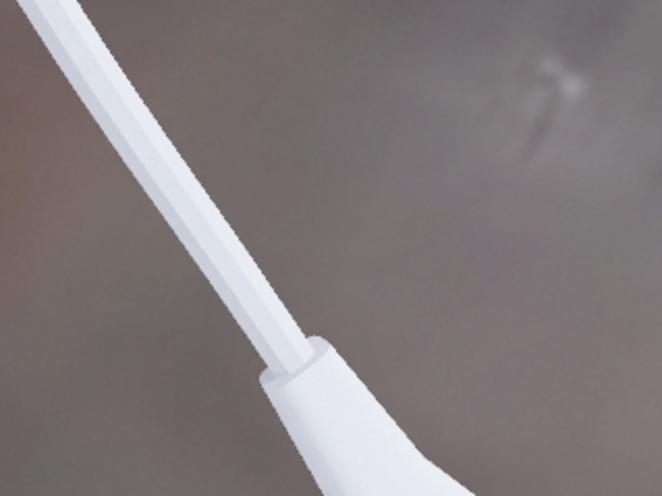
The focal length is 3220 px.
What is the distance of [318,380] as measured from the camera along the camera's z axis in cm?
29.5

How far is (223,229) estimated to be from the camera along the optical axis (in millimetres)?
290

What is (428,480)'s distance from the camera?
0.984 feet

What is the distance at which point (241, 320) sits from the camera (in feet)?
0.962

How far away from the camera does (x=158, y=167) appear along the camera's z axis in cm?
28.5

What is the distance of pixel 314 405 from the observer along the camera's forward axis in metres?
0.295

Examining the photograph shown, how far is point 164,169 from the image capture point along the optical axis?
0.936ft
